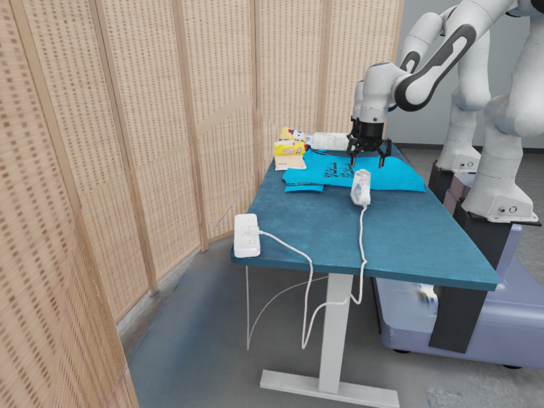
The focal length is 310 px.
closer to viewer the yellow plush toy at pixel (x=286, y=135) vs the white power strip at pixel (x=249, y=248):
The white power strip.
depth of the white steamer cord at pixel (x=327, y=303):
2.9 ft.
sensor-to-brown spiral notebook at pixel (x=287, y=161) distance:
5.3 ft.
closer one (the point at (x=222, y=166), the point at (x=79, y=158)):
The point at (x=79, y=158).
